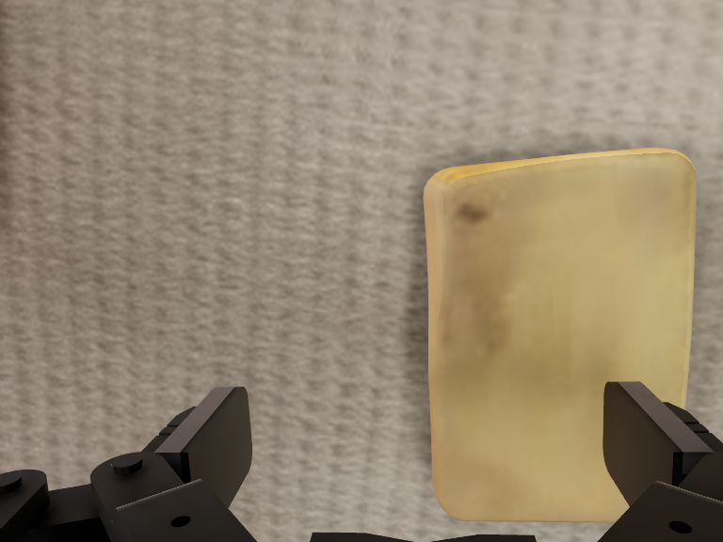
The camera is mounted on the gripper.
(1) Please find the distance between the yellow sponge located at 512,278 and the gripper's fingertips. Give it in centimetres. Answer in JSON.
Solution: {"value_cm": 4.4}
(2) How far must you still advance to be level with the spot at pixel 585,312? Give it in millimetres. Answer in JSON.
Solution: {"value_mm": 21}
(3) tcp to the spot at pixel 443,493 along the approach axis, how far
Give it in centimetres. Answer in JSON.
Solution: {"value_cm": 2.3}
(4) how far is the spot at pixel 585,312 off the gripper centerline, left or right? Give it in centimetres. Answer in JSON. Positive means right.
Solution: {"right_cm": 4.4}
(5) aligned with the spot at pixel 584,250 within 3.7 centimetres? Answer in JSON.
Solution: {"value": false}
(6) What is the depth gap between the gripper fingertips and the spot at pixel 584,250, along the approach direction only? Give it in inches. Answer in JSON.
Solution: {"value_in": 0.8}
